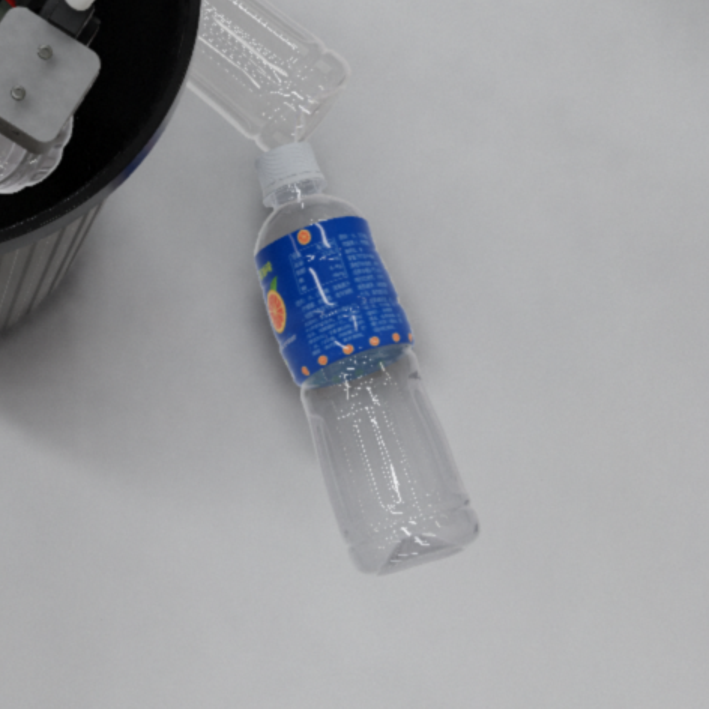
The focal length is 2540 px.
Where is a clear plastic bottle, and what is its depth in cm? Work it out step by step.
Position in the image: (361, 419)
Edges: (286, 177), (422, 564)
Size in the image = √((422 − 286)² + (564 − 177)²) = 410 px
Physical size ≈ 20.0 cm
Distance = focal length × physical size ÷ size in the image = 2540 × 20.0 ÷ 410 = 123.9 cm
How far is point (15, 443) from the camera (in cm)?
124.4
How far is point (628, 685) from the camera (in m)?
1.240
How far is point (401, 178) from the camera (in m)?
1.309
